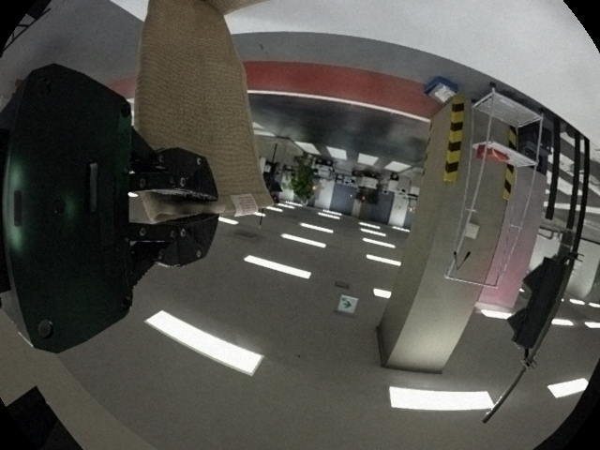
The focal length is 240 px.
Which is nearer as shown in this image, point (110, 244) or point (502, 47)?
point (110, 244)

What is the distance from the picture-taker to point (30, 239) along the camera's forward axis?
3.0cm

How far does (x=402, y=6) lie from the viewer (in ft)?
0.74

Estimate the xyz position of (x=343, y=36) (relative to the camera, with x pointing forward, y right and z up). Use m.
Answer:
(1.275, 0.303, 1.312)

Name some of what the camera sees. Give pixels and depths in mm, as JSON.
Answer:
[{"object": "rack", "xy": [491, 107], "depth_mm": 1186}]

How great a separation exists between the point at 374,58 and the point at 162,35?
1846 millimetres

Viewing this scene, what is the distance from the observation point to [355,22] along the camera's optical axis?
0.30 meters

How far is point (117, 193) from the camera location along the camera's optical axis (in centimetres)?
6.4

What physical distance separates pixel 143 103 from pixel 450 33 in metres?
0.44

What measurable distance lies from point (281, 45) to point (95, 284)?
2.10m

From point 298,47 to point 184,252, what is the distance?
2020mm

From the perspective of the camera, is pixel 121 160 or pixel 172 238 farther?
pixel 172 238

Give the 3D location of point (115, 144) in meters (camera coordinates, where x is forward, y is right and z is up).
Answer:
(0.060, -0.062, 0.027)

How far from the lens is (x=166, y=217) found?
0.581ft

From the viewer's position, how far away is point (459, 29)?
22.3cm

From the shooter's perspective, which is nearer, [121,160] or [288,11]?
[121,160]

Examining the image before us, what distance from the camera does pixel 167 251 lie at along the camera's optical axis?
0.373 ft

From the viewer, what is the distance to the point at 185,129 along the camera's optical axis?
0.20m
